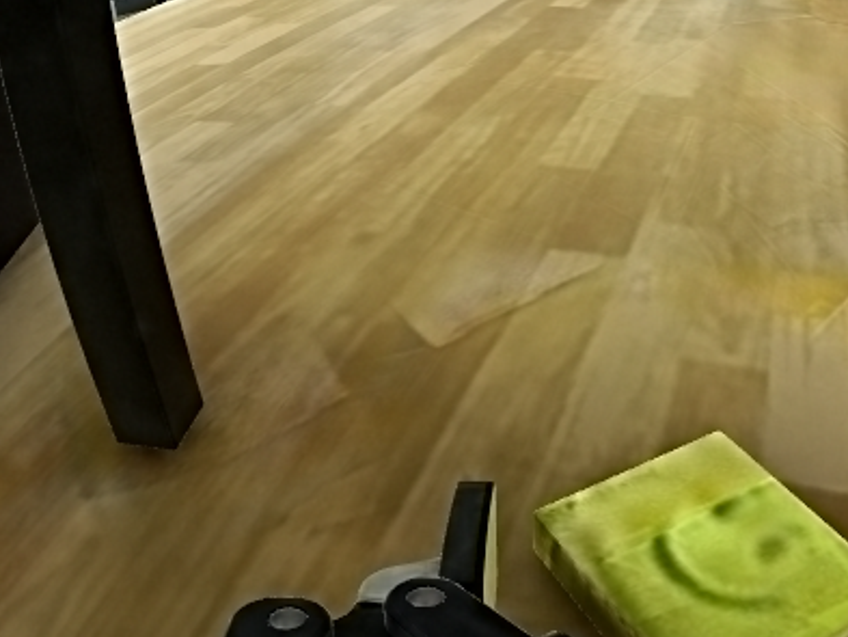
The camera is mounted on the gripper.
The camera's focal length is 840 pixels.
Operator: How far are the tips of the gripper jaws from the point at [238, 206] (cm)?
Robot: The distance separating the point at [238, 206] from the fingertips is 24.4 centimeters.
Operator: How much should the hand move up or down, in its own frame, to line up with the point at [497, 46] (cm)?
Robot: In the end effector's frame, the vertical correction needed to align with the point at [497, 46] is 11.8 centimeters up.
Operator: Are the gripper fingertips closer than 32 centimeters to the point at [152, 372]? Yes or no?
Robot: Yes
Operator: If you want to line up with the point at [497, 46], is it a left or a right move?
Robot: In the photo, the point at [497, 46] is found to the left of the gripper.
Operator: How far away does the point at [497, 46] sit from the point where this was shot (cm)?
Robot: In this image, the depth of the point at [497, 46] is roughly 51.8 centimeters.
